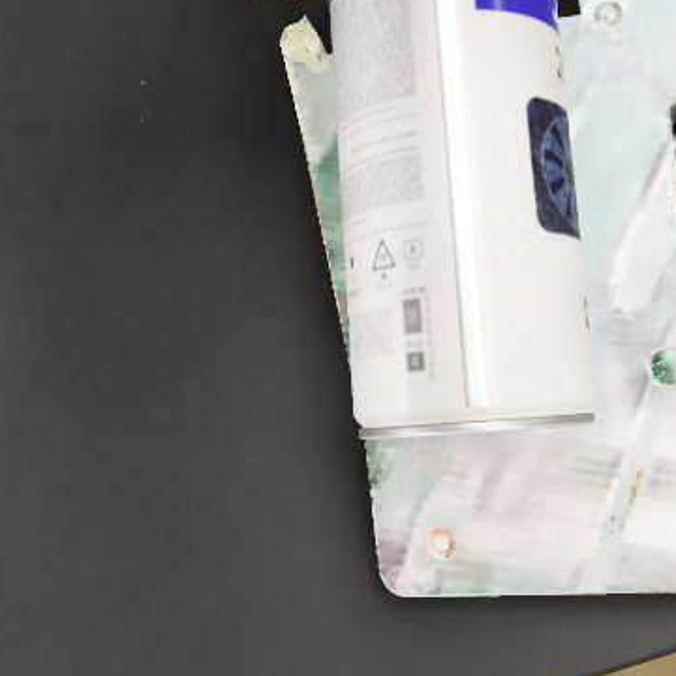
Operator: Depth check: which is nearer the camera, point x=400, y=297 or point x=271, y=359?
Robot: point x=400, y=297
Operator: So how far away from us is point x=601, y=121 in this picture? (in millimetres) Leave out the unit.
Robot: 342
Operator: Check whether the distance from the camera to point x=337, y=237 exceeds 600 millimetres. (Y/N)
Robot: N
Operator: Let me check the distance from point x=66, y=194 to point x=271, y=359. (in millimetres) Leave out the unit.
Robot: 121
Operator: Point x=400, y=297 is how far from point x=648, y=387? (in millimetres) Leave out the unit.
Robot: 136
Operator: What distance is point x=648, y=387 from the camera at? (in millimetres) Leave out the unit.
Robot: 327
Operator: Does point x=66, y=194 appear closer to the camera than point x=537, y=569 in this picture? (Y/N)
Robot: N
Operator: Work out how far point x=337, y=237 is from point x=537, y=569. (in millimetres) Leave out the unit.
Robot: 136
